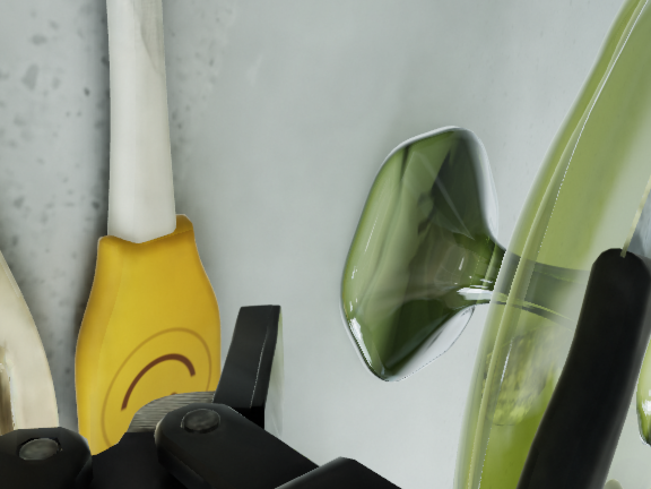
the surface at [327, 230] vs the black handled knife seen at [590, 411] closest: black handled knife seen at [590, 411]
lens-to-surface at [598, 20] distance (millimetres): 500
camera depth of the surface at [404, 385] (millimetres): 427
